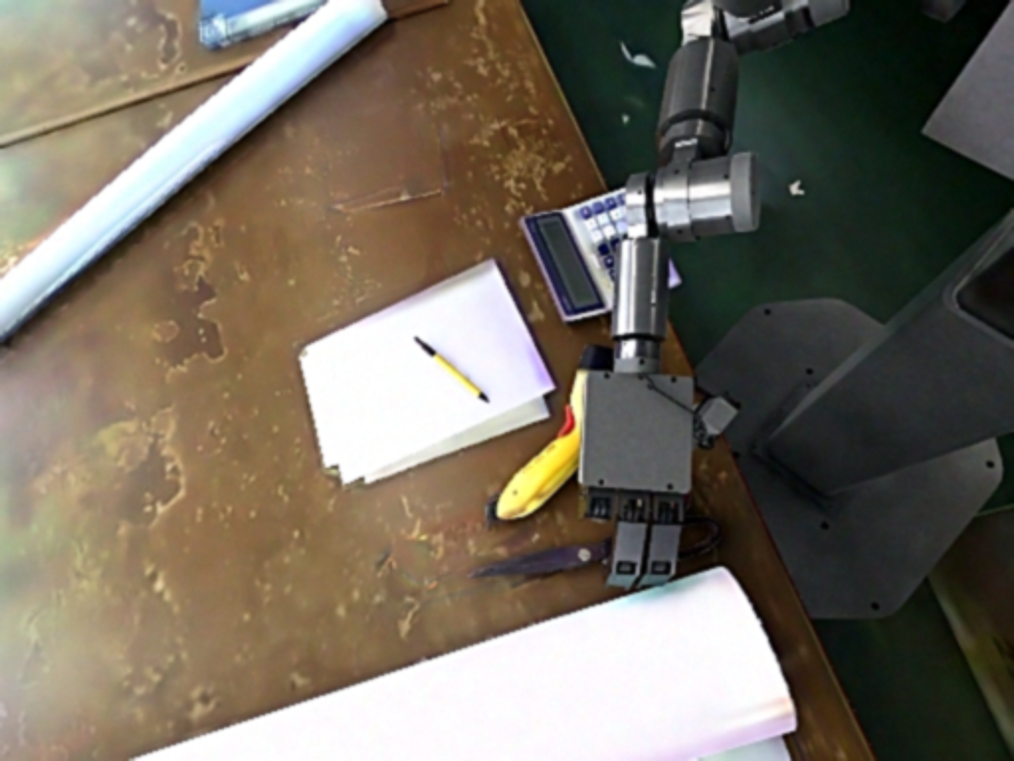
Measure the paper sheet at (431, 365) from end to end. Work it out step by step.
Physical size ~ 28.9 cm
Edge pixels: (325, 414), (524, 323)
Size in the image = sqrt((524 - 325)**2 + (414 - 323)**2) = 219 px
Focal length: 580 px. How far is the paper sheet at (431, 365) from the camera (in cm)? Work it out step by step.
Depth = focal length * physical size / size in the image = 580 * 28.9 / 219 = 76.5 cm
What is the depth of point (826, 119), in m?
1.742
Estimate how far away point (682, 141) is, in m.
0.542
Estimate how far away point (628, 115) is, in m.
1.865
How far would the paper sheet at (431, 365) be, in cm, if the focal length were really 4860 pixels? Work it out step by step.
Depth = focal length * physical size / size in the image = 4860 * 28.9 / 219 = 641.3 cm
